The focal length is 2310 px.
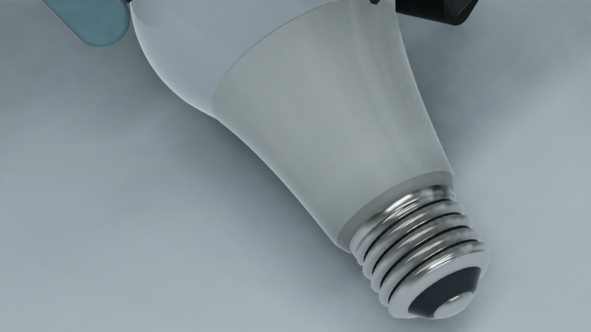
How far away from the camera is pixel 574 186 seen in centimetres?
56.4

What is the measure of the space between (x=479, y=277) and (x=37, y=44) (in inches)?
5.71

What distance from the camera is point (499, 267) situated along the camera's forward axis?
1.792 ft

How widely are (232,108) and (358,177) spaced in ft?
0.115

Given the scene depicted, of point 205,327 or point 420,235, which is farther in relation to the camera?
point 205,327

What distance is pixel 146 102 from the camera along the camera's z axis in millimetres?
575

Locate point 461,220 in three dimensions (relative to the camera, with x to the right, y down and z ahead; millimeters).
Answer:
(36, 12, 501)

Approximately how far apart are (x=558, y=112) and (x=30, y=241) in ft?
0.449

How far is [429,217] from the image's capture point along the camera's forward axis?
498 mm

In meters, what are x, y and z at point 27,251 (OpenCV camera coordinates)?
(-0.063, 0.020, 0.542)

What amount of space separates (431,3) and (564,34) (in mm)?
70

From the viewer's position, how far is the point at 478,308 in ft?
1.764

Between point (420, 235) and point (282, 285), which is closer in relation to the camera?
point (420, 235)

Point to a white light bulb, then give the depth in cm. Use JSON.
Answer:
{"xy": [374, 198], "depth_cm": 49.8}

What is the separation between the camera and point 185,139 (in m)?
0.567

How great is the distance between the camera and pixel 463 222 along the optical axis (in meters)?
0.502

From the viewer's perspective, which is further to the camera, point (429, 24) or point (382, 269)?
point (429, 24)

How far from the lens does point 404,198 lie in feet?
1.635
